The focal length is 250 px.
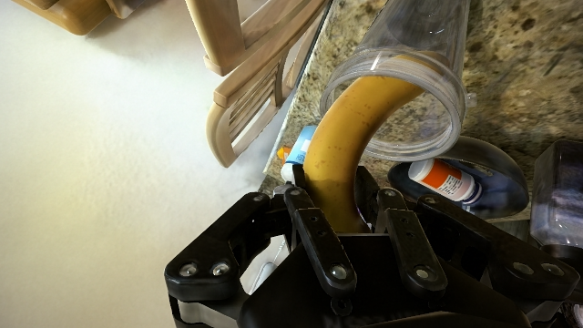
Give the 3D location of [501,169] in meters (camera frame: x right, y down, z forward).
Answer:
(0.257, 0.006, 0.307)

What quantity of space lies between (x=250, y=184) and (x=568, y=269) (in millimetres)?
887

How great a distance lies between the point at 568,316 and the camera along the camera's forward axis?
64.5 cm

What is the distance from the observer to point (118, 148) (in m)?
0.876

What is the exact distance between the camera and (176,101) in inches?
38.33

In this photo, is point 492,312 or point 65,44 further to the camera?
point 65,44

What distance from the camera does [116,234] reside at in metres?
0.794

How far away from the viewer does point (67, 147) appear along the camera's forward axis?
84.2 centimetres

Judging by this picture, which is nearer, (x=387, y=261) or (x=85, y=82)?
(x=387, y=261)

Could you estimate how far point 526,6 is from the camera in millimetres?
218

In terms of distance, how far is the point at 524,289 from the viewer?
0.265 feet

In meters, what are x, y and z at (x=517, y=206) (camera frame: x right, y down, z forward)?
(0.322, 0.060, 0.357)

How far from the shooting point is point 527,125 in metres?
0.311

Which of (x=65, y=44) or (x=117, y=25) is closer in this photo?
(x=65, y=44)

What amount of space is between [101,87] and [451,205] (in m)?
1.163

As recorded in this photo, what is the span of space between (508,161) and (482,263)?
28.9 cm

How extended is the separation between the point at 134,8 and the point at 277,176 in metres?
0.923
